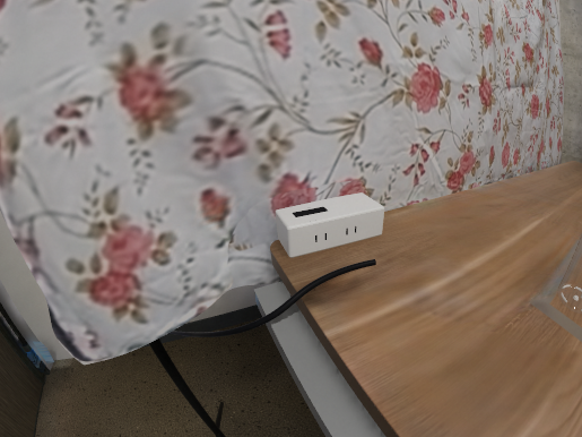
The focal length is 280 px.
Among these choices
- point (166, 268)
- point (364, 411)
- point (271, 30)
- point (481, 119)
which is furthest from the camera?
point (481, 119)

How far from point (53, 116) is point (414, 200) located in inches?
19.76

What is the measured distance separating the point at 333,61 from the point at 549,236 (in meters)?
0.414

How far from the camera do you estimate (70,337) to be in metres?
0.225

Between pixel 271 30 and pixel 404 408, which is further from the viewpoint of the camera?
pixel 271 30

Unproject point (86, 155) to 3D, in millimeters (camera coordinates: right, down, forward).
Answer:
(-190, -57, 206)

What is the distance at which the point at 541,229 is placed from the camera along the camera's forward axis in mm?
324

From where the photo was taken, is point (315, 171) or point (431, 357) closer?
point (431, 357)

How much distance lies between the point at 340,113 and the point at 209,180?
0.174 meters

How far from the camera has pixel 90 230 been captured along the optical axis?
22.3 cm

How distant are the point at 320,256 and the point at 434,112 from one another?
0.969ft

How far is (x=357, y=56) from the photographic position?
0.296 metres

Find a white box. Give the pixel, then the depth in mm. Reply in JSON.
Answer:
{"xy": [357, 219], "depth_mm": 326}

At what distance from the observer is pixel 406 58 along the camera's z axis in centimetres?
32.4

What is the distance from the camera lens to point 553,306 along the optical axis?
0.621 ft

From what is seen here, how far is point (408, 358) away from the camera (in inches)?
7.22

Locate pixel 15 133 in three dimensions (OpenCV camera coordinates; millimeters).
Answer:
(-238, -72, 149)

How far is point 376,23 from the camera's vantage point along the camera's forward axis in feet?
0.928
